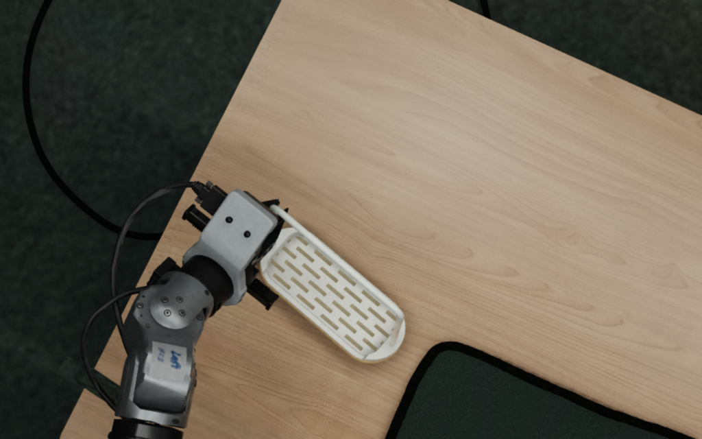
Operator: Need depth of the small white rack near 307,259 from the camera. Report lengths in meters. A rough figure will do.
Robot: In this image, the depth of the small white rack near 307,259 is roughly 1.6 metres.
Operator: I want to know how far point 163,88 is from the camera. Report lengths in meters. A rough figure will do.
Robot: From the lens, point 163,88 is about 2.3 metres away.
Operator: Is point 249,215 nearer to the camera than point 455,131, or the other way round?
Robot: Of point 455,131 and point 249,215, the shallower in depth is point 249,215.
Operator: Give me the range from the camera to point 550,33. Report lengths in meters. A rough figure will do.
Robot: The depth of point 550,33 is 2.4 metres.
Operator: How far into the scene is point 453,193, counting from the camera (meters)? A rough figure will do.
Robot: Point 453,193 has a depth from the camera of 1.6 metres.
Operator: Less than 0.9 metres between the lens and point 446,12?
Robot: No
